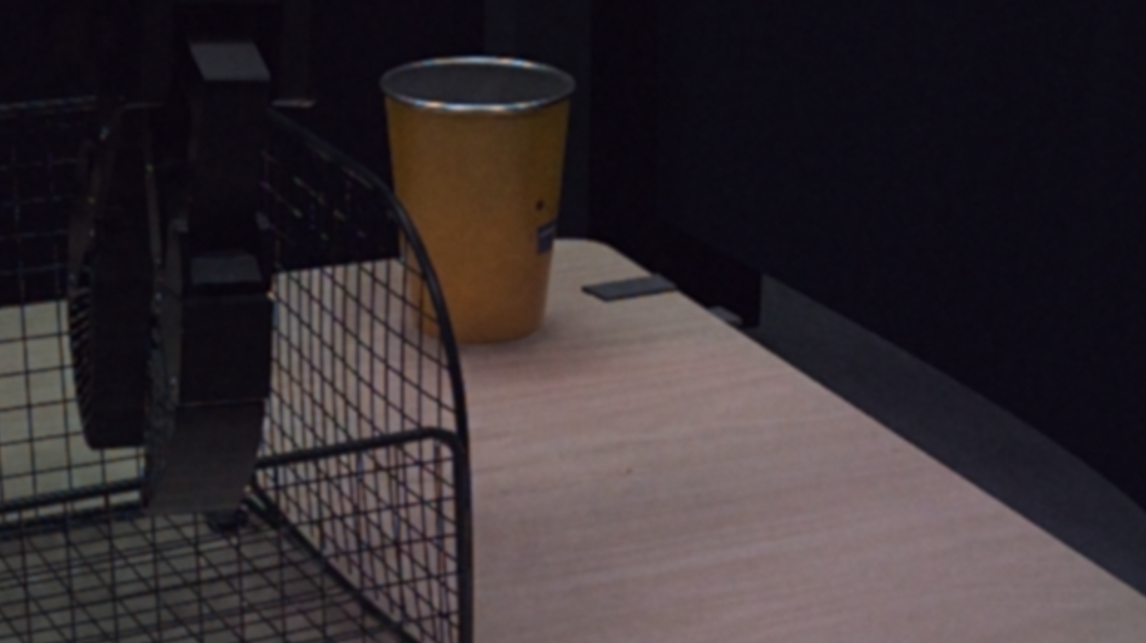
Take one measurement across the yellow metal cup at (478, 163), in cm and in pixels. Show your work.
Real span ≈ 13.2 cm
Opposite edges: (478, 58), (478, 345)
Apparent span = 345 - 58 = 287 px
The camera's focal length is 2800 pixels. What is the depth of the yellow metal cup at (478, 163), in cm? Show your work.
Distance from the camera = focal length × real span / apparent span = 2800 × 13.2 / 287 = 128.8 cm
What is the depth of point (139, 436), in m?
0.83
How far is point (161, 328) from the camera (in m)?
0.76
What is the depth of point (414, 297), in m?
1.24
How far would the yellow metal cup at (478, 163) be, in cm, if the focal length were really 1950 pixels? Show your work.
Distance from the camera = focal length × real span / apparent span = 1950 × 13.2 / 287 = 89.7 cm
